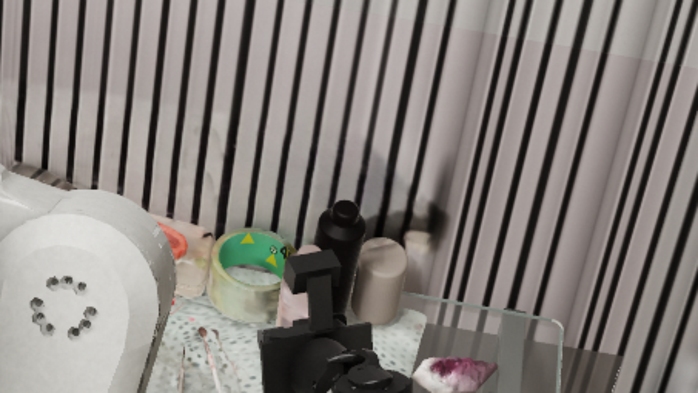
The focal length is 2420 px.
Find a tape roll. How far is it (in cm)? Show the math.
Position in the image: (259, 241)
Edges: (234, 318), (261, 228)
Size in pixels = √((261 − 234)² + (318 − 228)²) = 94 px
Real size ≈ 10.0 cm
Distance = focal length × real size ÷ size in pixels = 2420 × 10.0 ÷ 94 = 257.4 cm
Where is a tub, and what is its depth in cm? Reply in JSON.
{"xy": [370, 276], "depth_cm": 240.4}
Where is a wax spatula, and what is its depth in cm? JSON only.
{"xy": [219, 392], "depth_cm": 235.0}
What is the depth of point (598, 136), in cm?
233.7
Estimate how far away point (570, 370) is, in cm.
255.4
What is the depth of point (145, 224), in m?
1.64
